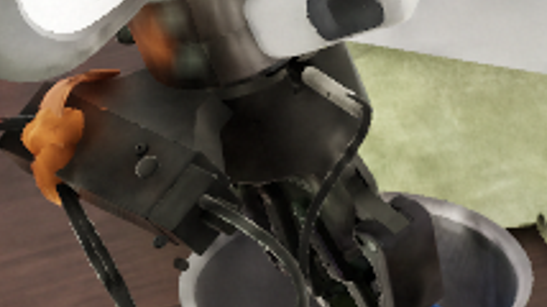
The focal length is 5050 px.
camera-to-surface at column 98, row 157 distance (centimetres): 210
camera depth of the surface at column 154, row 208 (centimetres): 205
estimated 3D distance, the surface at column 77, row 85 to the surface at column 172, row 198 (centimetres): 11
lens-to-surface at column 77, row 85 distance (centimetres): 214
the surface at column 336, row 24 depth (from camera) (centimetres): 209
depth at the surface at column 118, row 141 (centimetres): 209
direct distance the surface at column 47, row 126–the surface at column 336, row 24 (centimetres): 13
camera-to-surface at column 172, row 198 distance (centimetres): 205
